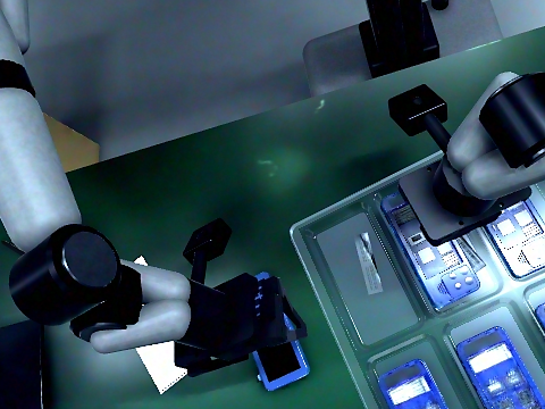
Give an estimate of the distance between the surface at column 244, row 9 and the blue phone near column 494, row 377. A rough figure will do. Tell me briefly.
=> Somewhere around 142 cm.
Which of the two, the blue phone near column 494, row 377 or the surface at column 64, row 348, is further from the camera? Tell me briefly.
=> The surface at column 64, row 348 sits farther back.
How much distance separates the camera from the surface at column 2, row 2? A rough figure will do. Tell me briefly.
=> 46 cm from the camera.
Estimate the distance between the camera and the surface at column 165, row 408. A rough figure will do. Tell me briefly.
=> I'd say 66 cm.
